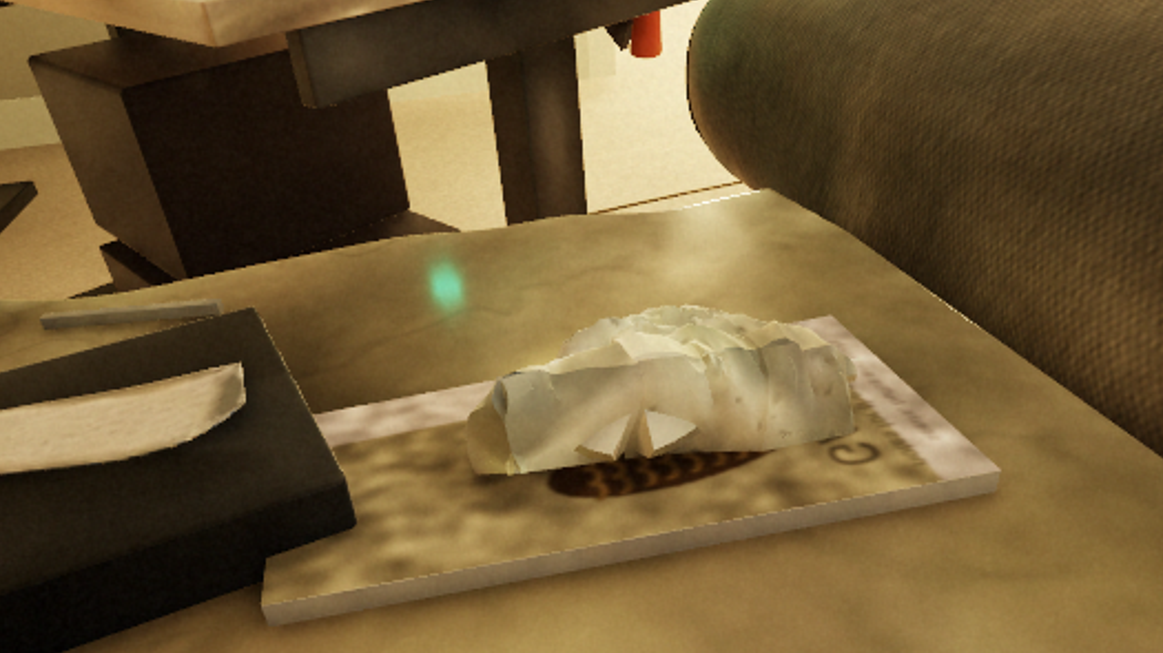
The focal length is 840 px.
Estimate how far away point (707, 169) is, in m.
2.404
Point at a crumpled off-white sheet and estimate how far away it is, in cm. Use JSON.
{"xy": [785, 401], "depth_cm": 28.5}
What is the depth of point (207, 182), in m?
1.213
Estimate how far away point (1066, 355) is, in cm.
34.3
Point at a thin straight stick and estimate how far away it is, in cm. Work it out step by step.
Location: (69, 319)
Edge pixels: (39, 322), (223, 306)
Size in the image = sqrt((223 - 39)**2 + (322 - 306)**2) = 185 px
Actual size ~ 9.6 cm
Depth = focal length * actual size / size in the image = 840 * 9.6 / 185 = 43.6 cm
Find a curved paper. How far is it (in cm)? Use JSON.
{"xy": [38, 448], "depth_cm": 29.2}
